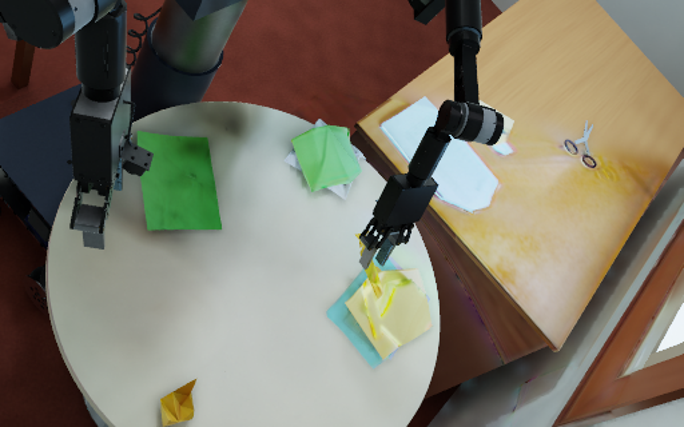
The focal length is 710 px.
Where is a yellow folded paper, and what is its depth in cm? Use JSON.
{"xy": [178, 399], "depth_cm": 118.9}
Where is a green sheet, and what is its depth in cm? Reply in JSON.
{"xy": [168, 191], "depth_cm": 137.3}
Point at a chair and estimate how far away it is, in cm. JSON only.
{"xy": [19, 75], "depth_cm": 208.4}
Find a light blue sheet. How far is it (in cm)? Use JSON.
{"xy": [350, 323], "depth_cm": 142.7}
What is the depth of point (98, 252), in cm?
125.7
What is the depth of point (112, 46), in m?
0.66
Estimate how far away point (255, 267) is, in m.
1.39
